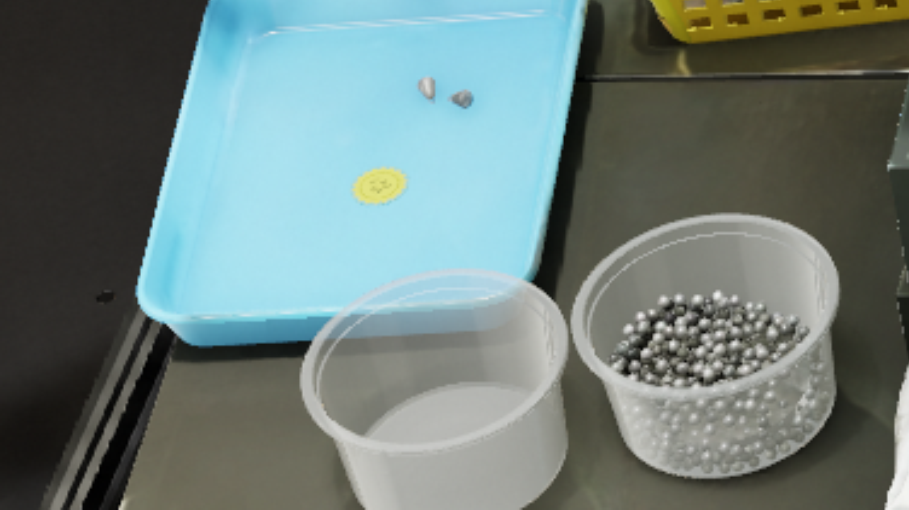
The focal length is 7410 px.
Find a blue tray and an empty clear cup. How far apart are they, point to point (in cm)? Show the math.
Blue tray: pixel (286, 245), depth ≈ 347.9 cm
Empty clear cup: pixel (470, 361), depth ≈ 337.6 cm
Difference in the image plane ≈ 10.2 cm
Depth difference = 347.9 - 337.6 = 10.3 cm
Straight-line distance = √(difference in the image plane² + depth difference²) = √(10.2² + 10.3²) = 14.5 cm
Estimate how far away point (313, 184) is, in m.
3.512
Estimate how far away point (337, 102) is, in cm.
355.9
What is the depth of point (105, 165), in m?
3.926
